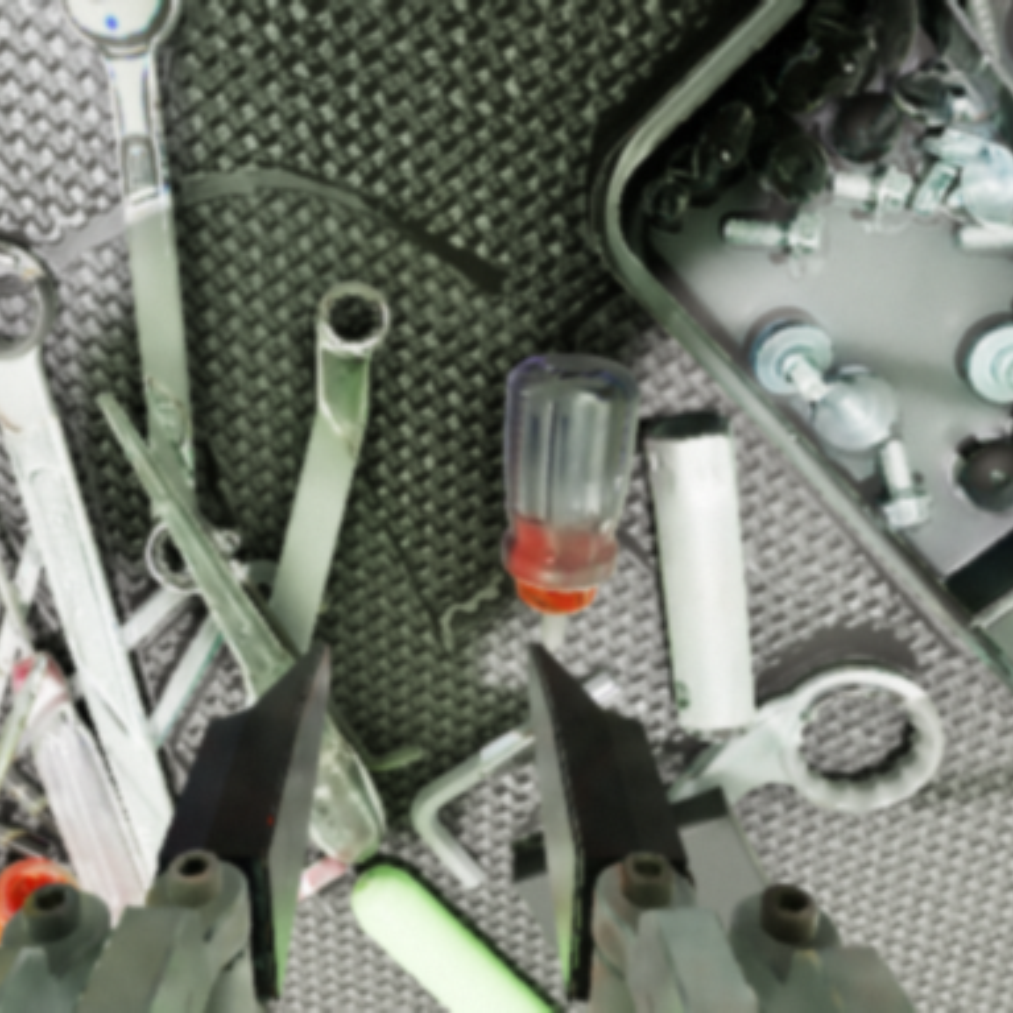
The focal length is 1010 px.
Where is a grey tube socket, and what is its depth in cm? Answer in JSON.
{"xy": [679, 447], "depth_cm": 20.1}
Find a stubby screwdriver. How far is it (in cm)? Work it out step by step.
Position in the image: (544, 433)
Edge pixels: (503, 499), (622, 505)
Span in pixels = √((622 - 503)² + (505 - 499)²) = 119 px
True span ≈ 2.4 cm
Distance = focal length · true span / span in pixels = 1010 · 2.4 / 119 = 20.4 cm
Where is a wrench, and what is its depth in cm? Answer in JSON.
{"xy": [138, 106], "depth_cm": 19.3}
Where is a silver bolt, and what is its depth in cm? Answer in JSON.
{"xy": [771, 233], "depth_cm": 19.4}
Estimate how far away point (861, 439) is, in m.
0.203
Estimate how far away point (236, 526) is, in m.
0.231
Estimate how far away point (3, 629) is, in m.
0.237
